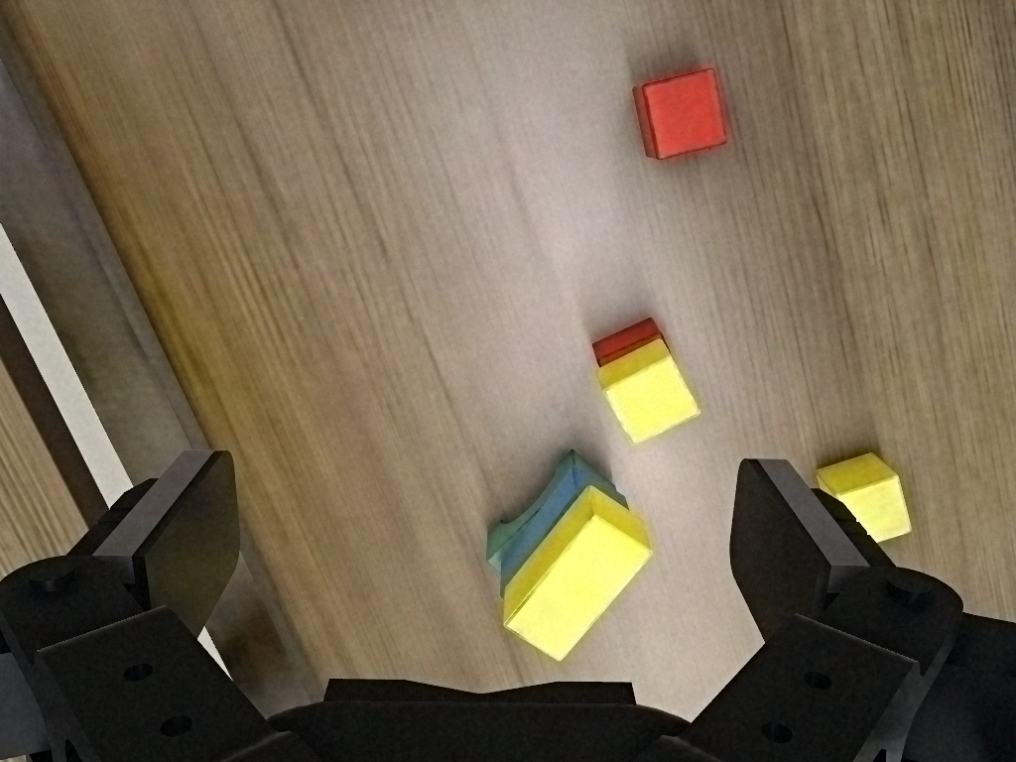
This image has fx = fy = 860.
I'm wondering whether the yellow cube near (633,391) is less wide than 7.6cm.
Yes.

What's the distance to the blue bar near (571,494) from the camera position? Use cm. Number only.
36.3

Guess the length of the yellow bar near (577,554). Use cm. Number only.
6.7

Tell me the width of the yellow bar near (577,554) in the real world. Use cm. Number only.
3.8

Looking at this photo, what's the depth of the yellow cube near (633,391)? Use cm. Number only.
34.4

